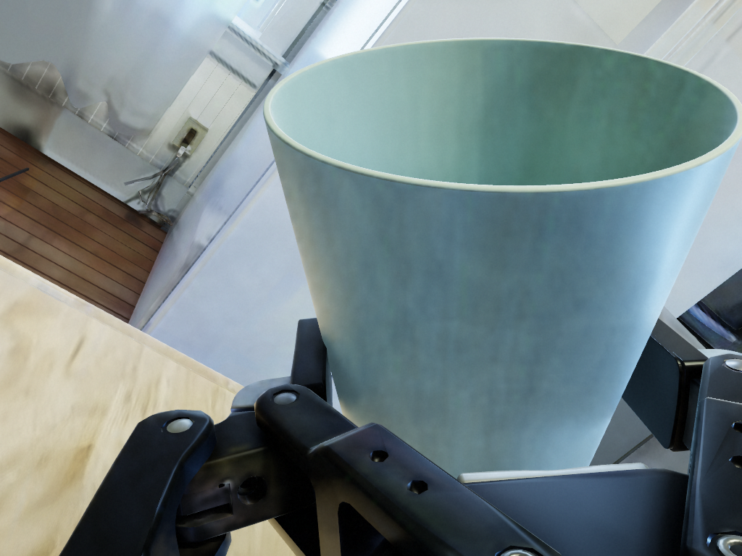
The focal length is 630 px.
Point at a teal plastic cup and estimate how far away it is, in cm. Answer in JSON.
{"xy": [554, 205], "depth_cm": 8.8}
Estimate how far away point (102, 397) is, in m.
0.33
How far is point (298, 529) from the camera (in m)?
0.12
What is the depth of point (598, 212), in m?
0.09
